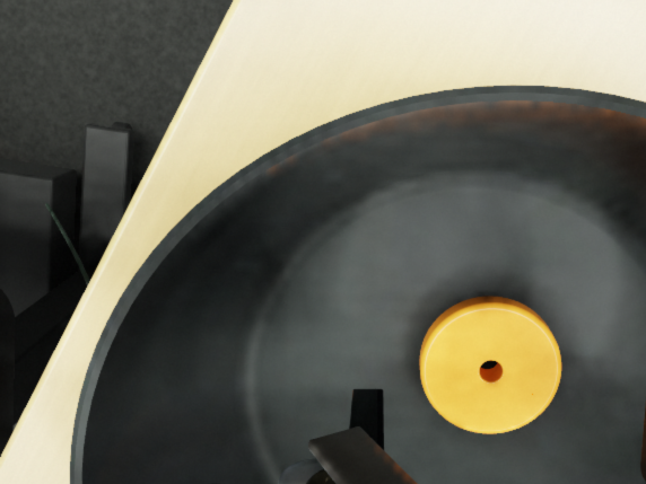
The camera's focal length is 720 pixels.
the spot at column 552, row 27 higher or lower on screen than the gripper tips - higher
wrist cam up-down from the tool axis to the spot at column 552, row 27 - 9.0 cm up
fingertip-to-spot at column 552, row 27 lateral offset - 1.4 cm to the right
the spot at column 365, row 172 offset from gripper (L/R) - 3.4 cm to the left
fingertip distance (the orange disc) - 2.9 cm
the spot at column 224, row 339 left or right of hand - left
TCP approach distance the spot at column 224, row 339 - 2.9 cm
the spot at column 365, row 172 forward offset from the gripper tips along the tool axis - 2.6 cm
